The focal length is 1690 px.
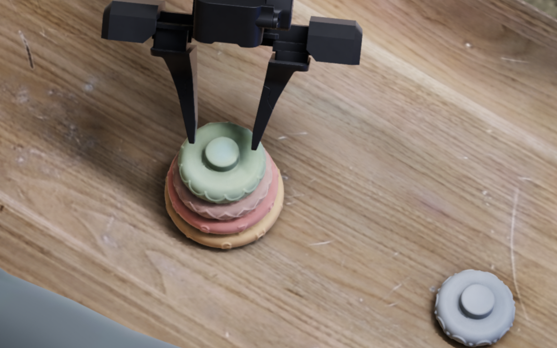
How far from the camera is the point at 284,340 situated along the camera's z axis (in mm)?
1287

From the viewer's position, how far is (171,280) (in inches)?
51.45

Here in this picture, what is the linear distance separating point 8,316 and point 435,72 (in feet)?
3.524

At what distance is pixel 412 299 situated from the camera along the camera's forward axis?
1305 millimetres

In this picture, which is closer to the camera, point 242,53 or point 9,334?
point 9,334

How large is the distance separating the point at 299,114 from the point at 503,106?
6.56 inches

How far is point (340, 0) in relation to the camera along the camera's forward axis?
56.10 inches

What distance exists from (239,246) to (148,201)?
0.083m

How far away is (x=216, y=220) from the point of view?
4.237ft

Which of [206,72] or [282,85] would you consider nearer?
[282,85]

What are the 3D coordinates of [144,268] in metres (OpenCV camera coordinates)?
(-0.104, 0.073, 1.311)

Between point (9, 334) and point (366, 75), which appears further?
point (366, 75)

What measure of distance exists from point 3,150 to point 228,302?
8.76 inches

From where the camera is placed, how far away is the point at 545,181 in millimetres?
1354

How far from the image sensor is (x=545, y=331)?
4.254ft

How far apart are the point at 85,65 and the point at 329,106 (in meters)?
0.203

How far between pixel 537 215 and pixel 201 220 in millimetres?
267

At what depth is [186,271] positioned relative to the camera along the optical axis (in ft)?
4.300

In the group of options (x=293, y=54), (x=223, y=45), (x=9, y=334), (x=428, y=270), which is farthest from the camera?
(x=223, y=45)

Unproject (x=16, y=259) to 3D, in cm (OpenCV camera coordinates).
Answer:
(-20.3, 6.6, 131.1)

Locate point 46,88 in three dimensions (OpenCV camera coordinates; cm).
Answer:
(-18.9, -7.0, 137.9)

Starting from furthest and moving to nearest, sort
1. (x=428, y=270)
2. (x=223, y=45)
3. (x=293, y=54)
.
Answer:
(x=223, y=45) > (x=428, y=270) > (x=293, y=54)

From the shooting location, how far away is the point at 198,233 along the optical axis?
1.307 meters
